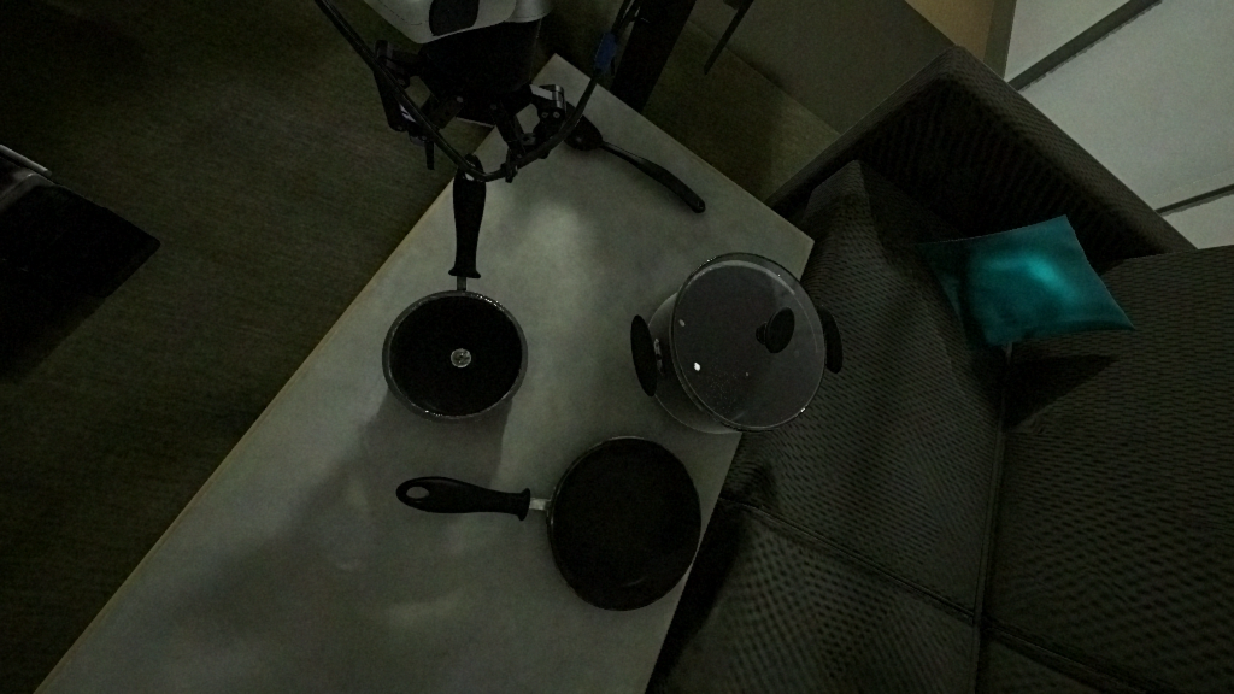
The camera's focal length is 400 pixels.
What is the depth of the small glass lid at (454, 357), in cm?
44.8
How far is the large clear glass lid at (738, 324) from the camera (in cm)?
50.9
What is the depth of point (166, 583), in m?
0.397
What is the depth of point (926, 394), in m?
0.819
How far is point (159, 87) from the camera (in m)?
0.870
